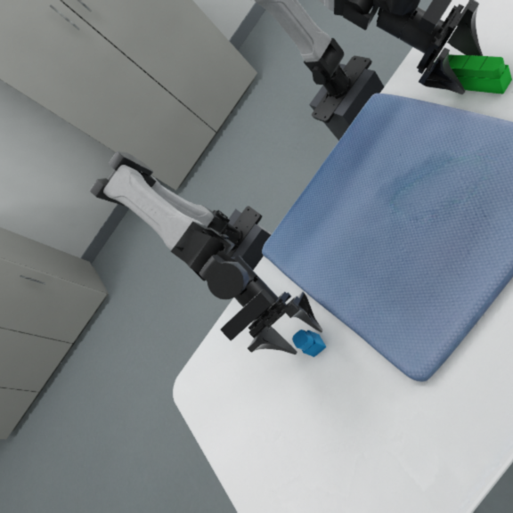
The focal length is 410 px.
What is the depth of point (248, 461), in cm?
77.6
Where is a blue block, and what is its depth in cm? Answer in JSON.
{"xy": [308, 344], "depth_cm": 73.5}
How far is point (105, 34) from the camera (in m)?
2.00
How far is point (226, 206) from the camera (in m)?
2.32
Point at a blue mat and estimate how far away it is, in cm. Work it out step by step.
Location: (374, 210)
Opposite edges: (338, 319), (497, 117)
Size in the image = √((497 − 338)² + (319 − 117)²) = 257 px
Physical size ≈ 44.7 cm
Distance = focal length × physical size ÷ size in the image = 410 × 44.7 ÷ 257 = 71.3 cm
